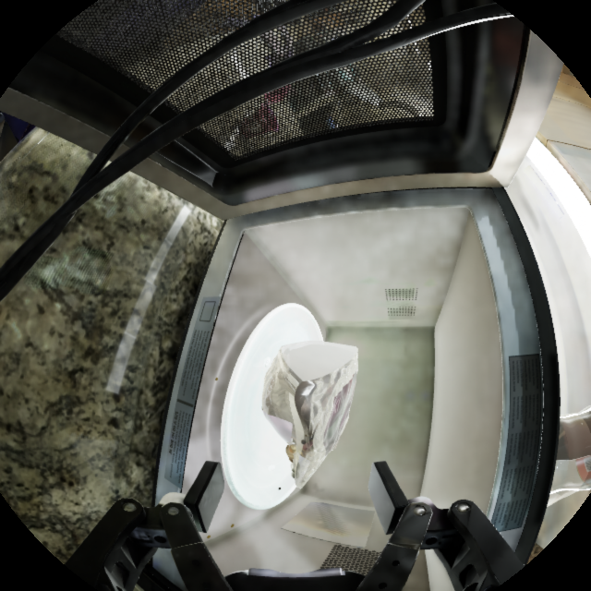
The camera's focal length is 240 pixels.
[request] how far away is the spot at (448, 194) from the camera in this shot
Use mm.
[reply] 158 millimetres.
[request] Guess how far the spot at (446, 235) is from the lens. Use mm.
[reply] 189 millimetres.
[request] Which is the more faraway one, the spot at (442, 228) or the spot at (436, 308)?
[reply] The spot at (436, 308).
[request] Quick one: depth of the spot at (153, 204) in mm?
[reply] 187 millimetres.
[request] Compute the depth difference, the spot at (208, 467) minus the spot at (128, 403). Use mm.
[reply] -61 millimetres.
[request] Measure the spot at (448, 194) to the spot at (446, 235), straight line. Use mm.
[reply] 44 millimetres.
